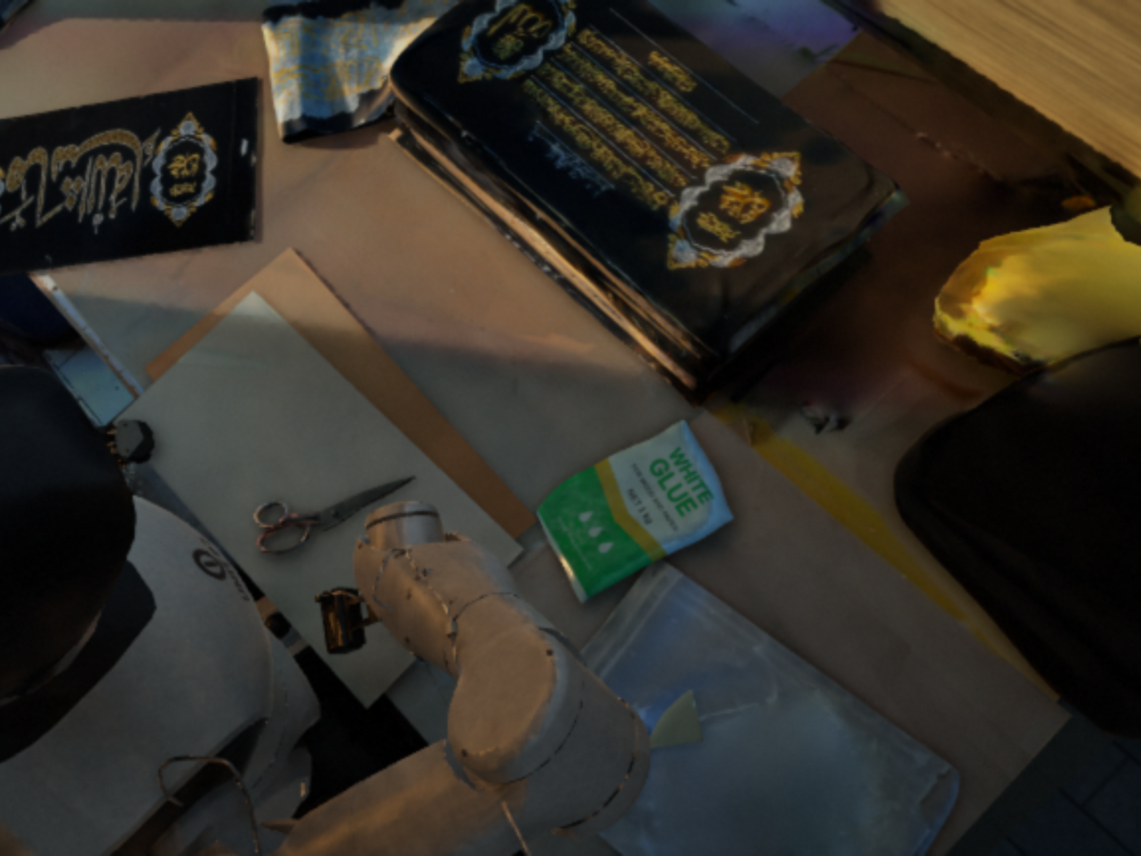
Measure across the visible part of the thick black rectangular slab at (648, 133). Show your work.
Real size ≈ 29.9 cm
Opposite edges: (564, 235), (716, 53)
Size in pixels = √((716 − 564)² + (235 − 53)²) = 237 px
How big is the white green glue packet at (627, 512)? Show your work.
Real size ≈ 21.5 cm
Opposite edges: (554, 552), (713, 466)
Size in pixels = √((713 − 554)² + (552 − 466)²) = 181 px
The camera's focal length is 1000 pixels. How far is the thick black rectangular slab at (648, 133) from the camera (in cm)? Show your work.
Depth = focal length × real size ÷ size in pixels = 1000 × 29.9 ÷ 237 = 126.2 cm
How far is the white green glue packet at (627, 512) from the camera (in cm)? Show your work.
Depth = focal length × real size ÷ size in pixels = 1000 × 21.5 ÷ 181 = 118.8 cm
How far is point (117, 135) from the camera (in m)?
1.561
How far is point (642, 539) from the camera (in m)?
1.179
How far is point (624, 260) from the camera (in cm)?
116.1
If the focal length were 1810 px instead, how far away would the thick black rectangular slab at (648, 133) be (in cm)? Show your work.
Depth = focal length × real size ÷ size in pixels = 1810 × 29.9 ÷ 237 = 228.4 cm
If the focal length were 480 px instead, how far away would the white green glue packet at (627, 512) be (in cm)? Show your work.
Depth = focal length × real size ÷ size in pixels = 480 × 21.5 ÷ 181 = 57.0 cm
